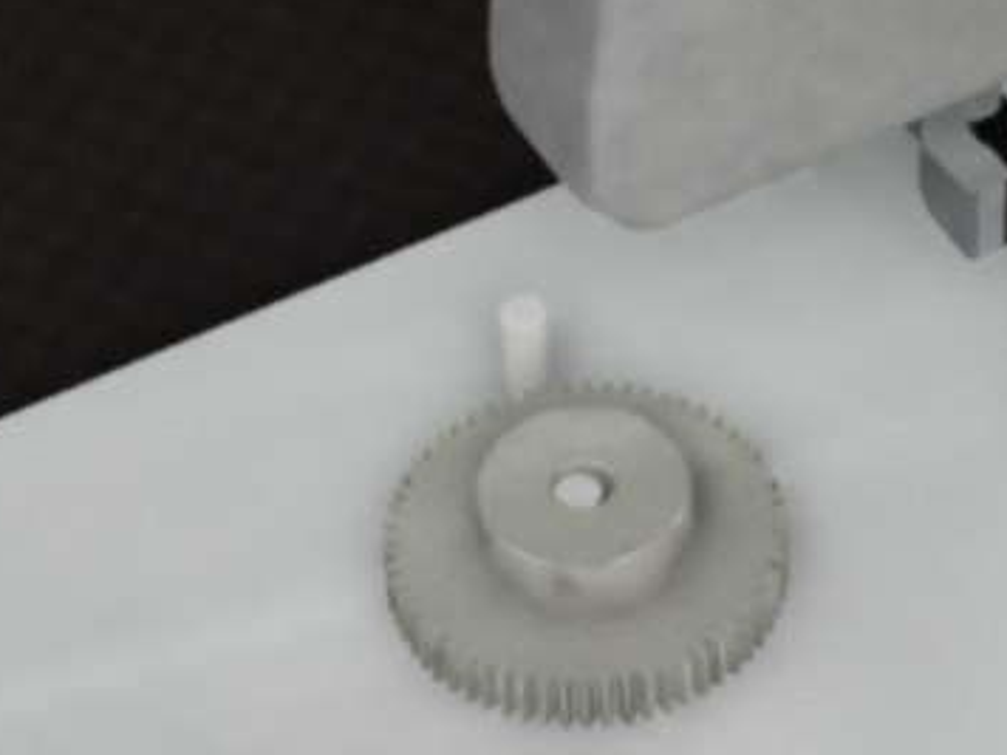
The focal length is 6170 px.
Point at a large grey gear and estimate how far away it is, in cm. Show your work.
Location: (555, 612)
Edges: (385, 554), (788, 554)
Size in pixels = 788 − 385 = 403 px
Real size ≈ 6.2 cm
Depth = focal length × real size ÷ size in pixels = 6170 × 6.2 ÷ 403 = 94.9 cm
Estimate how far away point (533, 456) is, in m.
0.95
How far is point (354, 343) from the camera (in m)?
1.00
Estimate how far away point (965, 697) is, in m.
0.94
